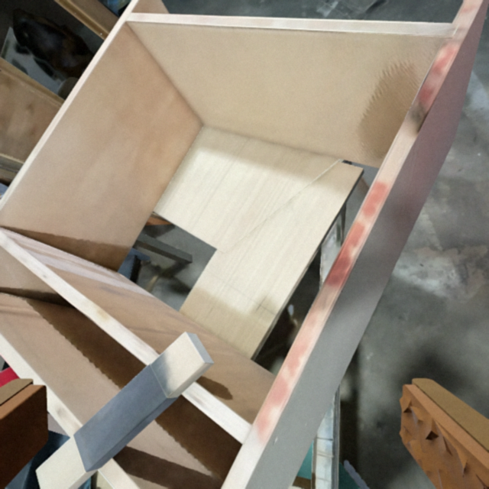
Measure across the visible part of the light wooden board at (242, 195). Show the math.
Physical span ≈ 25.9 cm
Opposite edges: (212, 246), (274, 142)
Span in the image = √((274 - 212)² + (246 - 142)²) = 121 px
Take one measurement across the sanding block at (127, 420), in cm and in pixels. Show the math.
Physical span ≈ 4.1 cm
Opposite edges: (109, 401), (138, 433)
Span in the image = √((138 - 109)² + (433 - 401)²) = 43 px
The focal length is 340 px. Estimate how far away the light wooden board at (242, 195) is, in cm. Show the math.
Depth = focal length · physical span / span in the image = 340 · 25.9 / 121 = 72.8 cm
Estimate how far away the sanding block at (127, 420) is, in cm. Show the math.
Depth = focal length · physical span / span in the image = 340 · 4.1 / 43 = 32.4 cm
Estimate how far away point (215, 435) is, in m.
0.49
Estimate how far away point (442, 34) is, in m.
0.34
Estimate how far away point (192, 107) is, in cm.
76.6
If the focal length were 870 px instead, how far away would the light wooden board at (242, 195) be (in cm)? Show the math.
Depth = focal length · physical span / span in the image = 870 · 25.9 / 121 = 186.2 cm
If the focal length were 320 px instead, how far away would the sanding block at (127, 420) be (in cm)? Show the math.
Depth = focal length · physical span / span in the image = 320 · 4.1 / 43 = 30.5 cm
